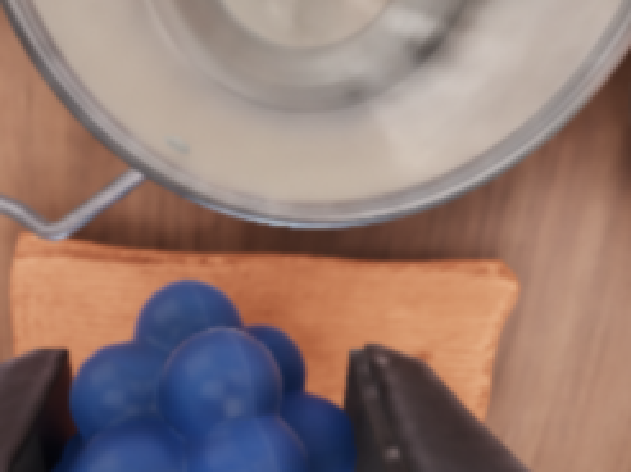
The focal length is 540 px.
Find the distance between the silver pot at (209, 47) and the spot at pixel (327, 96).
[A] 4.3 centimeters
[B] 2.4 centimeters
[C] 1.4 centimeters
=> B
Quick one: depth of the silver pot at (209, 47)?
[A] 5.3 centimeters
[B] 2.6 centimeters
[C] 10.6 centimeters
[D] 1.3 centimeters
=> C
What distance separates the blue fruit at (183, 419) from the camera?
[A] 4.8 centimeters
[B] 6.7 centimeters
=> B
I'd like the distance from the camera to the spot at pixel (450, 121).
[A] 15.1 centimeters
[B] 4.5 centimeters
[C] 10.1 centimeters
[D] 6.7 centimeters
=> C
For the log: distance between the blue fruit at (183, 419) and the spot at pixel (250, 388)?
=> 1.0 centimeters
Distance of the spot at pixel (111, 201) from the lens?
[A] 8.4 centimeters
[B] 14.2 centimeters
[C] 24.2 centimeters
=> A
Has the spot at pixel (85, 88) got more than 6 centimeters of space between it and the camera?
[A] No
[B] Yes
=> B
